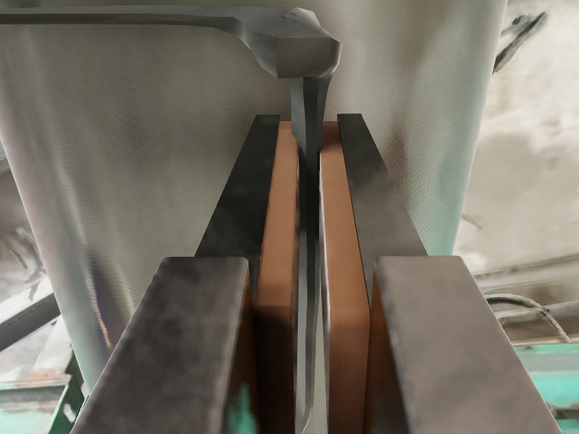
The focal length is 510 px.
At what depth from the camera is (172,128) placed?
3.82 inches

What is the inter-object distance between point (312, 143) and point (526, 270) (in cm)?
130.5

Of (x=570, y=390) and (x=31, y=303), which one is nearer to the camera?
(x=570, y=390)

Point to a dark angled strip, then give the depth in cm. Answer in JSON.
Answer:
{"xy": [281, 46], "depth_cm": 5.2}

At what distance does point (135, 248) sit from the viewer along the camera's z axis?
11.7cm

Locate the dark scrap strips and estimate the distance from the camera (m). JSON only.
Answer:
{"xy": [500, 58], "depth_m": 0.959}

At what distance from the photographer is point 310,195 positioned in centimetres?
7.1

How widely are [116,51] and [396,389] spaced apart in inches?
3.26

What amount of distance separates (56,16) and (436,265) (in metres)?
0.059

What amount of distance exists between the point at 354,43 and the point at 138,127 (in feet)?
0.145

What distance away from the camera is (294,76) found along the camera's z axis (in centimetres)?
5.5

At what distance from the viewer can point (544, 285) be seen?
120.7cm

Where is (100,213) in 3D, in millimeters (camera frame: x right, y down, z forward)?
(-43, -1, 115)

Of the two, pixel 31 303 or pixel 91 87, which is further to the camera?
pixel 31 303

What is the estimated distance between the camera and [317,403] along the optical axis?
0.494 feet

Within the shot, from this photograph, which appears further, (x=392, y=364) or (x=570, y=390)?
(x=570, y=390)

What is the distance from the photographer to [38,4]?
9.1cm

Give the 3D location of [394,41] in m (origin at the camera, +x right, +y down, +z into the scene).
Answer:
(0.020, -0.034, 0.098)

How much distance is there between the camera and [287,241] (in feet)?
0.157
